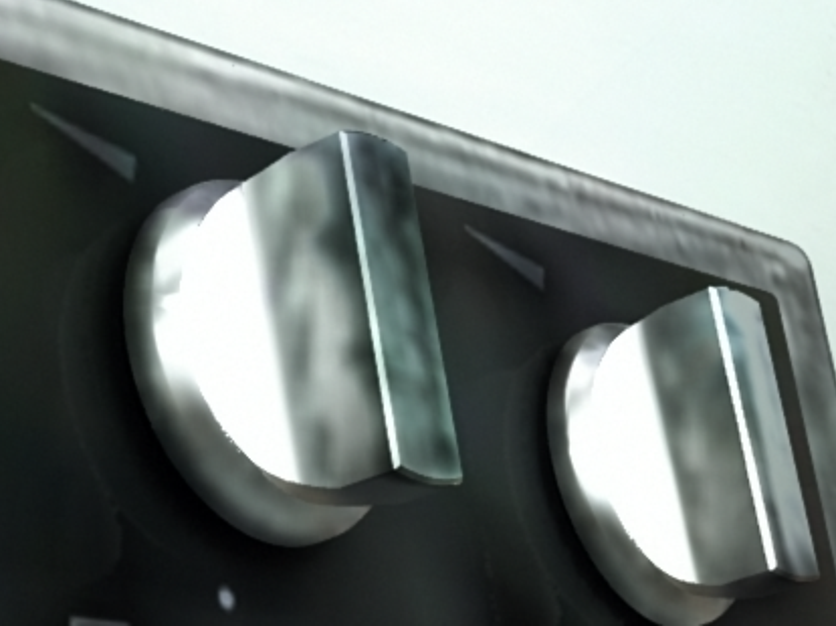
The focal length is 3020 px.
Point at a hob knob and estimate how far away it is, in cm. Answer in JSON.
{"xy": [657, 479], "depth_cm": 39.1}
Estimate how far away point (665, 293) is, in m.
0.430
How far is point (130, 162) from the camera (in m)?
0.349
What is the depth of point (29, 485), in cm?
31.5
